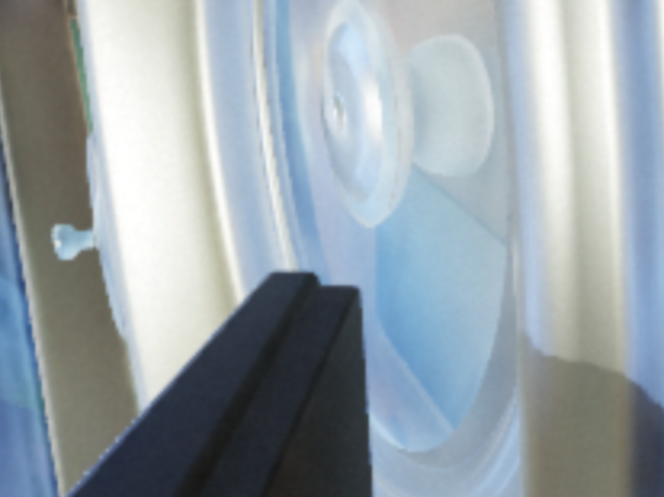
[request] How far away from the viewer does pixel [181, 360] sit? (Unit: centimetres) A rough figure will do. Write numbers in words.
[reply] Thirty-three centimetres
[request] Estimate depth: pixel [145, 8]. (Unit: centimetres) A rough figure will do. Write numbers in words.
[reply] Thirty-three centimetres
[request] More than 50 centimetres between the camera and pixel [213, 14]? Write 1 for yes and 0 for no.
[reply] 0
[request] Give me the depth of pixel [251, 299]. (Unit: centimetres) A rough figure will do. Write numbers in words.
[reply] Seven centimetres
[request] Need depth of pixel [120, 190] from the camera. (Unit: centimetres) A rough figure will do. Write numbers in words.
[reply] Thirty-five centimetres
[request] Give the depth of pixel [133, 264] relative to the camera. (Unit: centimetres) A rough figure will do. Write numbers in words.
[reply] Thirty-five centimetres
